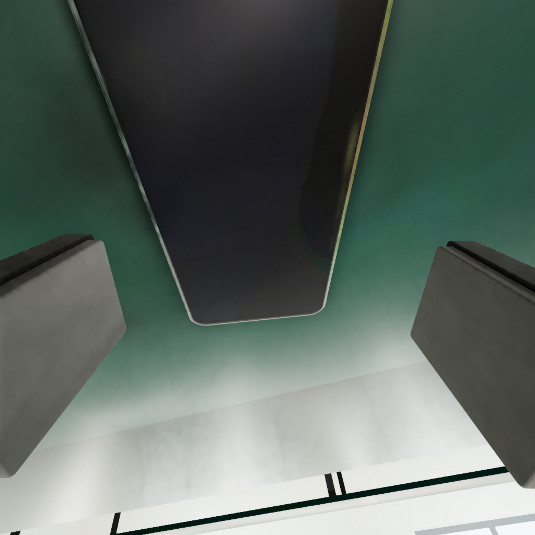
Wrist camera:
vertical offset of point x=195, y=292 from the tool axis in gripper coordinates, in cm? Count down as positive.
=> 3.3
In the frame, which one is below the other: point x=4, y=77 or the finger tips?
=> the finger tips
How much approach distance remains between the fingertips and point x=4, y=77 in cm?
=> 3.1
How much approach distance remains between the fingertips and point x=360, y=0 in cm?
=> 2.8
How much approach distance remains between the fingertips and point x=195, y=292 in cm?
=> 5.4
